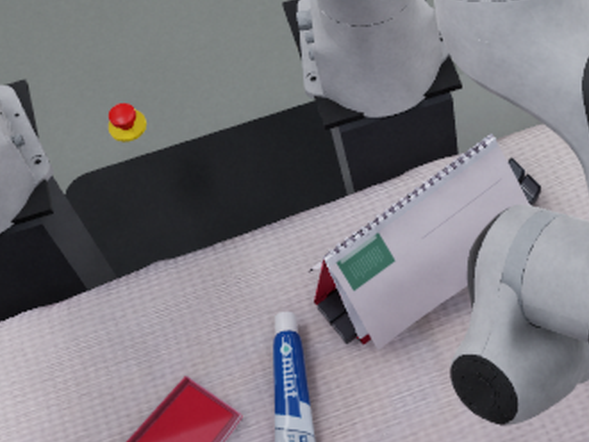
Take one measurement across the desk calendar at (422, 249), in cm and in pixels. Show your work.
True size ≈ 21.9 cm
Edges: (344, 306), (517, 181)
Size in pixels = sqrt((517 - 344)^2 + (306 - 181)^2) = 213 px
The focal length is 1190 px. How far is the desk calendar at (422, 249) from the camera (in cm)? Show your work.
Depth = focal length * true size / size in pixels = 1190 * 21.9 / 213 = 122.4 cm
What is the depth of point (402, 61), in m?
1.356
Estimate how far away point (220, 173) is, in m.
2.078
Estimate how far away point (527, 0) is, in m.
0.809
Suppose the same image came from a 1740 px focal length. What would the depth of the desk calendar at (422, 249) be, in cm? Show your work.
Depth = focal length * true size / size in pixels = 1740 * 21.9 / 213 = 178.9 cm
